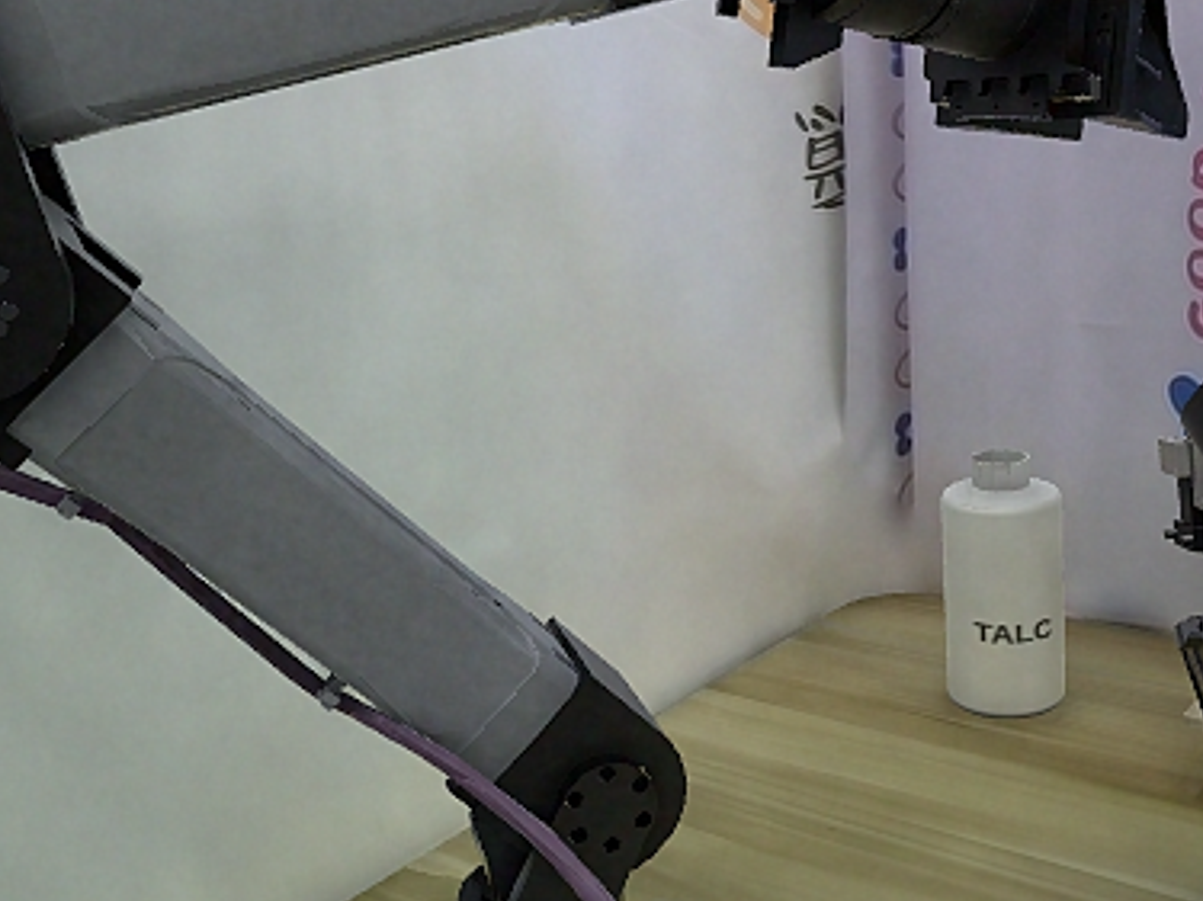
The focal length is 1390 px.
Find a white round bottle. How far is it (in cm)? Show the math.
Pixel: (1018, 636)
Edges: (999, 449), (1008, 717)
Size in pixels = √((1008 − 999)² + (717 − 449)²) = 268 px
Actual size ≈ 15.5 cm
Distance from the camera = focal length × actual size / size in pixels = 1390 × 15.5 / 268 = 80.4 cm
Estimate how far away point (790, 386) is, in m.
0.927
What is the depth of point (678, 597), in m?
0.850
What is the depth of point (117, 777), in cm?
56.0
